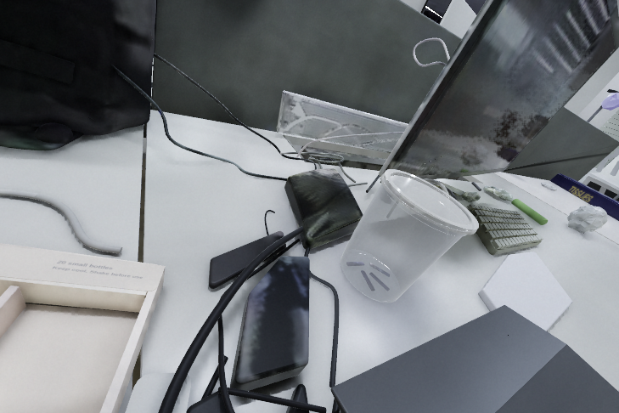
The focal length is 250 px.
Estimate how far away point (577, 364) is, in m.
0.270
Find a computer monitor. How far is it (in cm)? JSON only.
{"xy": [571, 37], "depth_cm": 42.8}
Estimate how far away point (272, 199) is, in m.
0.432
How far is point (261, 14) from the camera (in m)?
0.575
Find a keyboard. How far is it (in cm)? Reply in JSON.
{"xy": [495, 229], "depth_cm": 59.7}
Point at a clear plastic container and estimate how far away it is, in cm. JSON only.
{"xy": [387, 255], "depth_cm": 28.4}
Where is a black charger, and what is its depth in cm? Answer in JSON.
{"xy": [278, 350], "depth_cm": 20.8}
